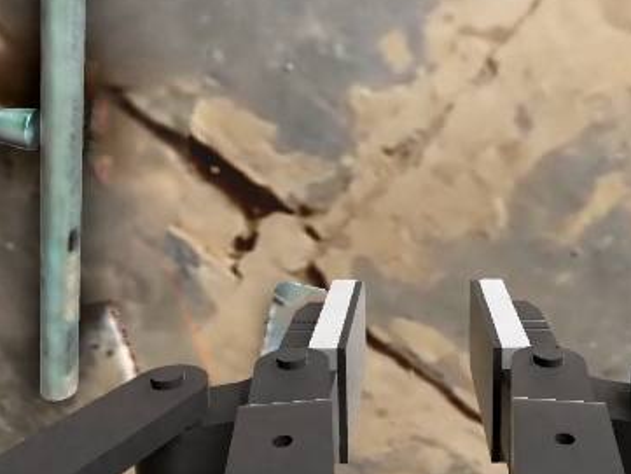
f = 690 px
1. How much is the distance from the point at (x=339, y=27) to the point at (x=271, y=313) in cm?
approx. 10.4 cm
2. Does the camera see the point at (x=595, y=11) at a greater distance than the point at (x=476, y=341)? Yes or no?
yes
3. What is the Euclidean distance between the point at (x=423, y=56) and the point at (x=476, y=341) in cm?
approx. 10.6 cm
